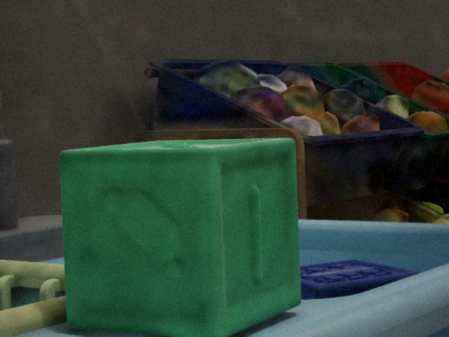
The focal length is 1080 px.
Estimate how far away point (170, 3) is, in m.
1.779
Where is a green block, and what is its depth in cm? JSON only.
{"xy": [211, 259], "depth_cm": 29.9}
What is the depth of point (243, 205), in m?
0.316
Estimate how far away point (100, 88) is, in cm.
164.5
